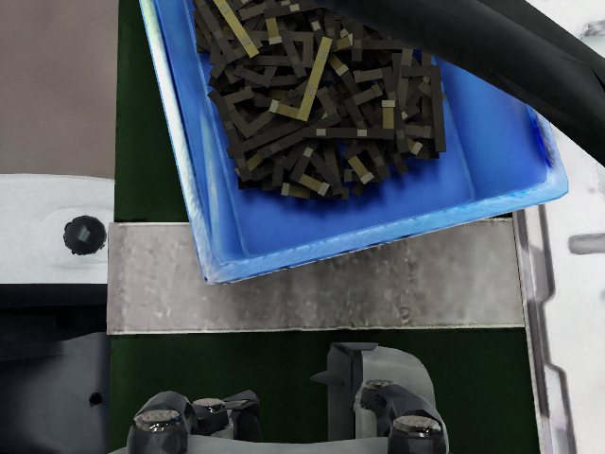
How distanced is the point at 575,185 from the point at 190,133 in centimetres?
16.8

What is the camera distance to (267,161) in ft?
0.745

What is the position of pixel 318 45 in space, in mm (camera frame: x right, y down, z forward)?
(7, -82, 225)

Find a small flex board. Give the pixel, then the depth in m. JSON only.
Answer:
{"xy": [278, 13], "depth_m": 0.223}

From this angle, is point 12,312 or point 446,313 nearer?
point 446,313

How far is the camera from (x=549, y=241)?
0.217 m

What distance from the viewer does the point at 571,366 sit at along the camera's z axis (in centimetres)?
21.0

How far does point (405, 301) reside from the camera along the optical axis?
227 millimetres

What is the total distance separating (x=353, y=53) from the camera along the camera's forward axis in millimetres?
223

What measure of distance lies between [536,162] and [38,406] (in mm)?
685

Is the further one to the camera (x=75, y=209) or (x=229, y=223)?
(x=75, y=209)

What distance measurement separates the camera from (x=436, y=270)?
0.751ft

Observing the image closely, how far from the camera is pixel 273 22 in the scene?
0.732 ft

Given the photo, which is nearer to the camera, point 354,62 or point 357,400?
point 357,400

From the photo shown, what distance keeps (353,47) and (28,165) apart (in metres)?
0.934

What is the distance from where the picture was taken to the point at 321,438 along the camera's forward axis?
220 mm

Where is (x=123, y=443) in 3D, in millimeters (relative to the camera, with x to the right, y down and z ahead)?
(-79, 96, 219)

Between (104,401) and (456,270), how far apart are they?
0.606 metres
